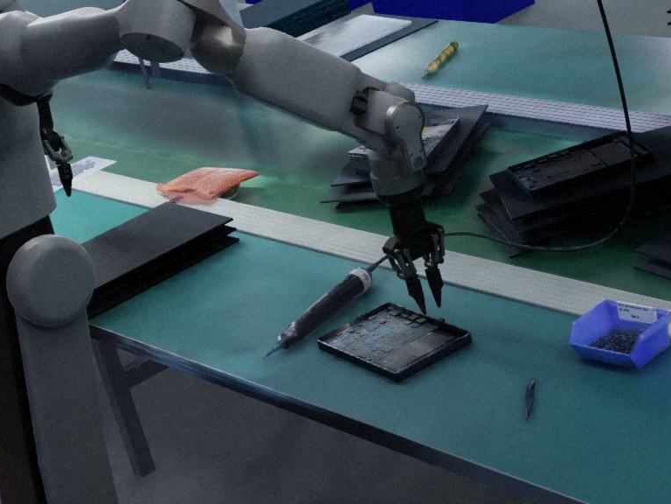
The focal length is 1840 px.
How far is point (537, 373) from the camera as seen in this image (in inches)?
97.80

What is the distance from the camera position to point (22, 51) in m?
2.564

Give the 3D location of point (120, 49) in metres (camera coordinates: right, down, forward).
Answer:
(-0.287, -0.270, 2.456)

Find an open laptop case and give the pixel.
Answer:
[418, 343]

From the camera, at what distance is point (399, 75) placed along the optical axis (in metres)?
3.903

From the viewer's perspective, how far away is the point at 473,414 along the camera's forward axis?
242.3 cm

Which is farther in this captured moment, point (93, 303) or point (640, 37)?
point (640, 37)

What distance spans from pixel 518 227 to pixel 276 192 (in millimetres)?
711

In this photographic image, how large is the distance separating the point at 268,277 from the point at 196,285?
0.134 m

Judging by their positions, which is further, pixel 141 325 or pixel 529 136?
pixel 529 136

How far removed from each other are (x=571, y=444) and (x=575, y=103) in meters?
1.288

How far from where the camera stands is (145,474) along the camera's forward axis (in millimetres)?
4174

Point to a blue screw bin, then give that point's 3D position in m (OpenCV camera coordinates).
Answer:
(608, 312), at (0.375, 0.083, 2.522)

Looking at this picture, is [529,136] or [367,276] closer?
[367,276]

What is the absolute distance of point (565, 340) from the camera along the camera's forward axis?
2.552 metres

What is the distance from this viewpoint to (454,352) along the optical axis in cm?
260.4

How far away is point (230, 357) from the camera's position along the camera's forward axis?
109.78 inches

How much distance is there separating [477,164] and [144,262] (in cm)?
65.5

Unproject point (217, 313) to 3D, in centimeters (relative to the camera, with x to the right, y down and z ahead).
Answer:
(-19.0, 9.9, 295.8)
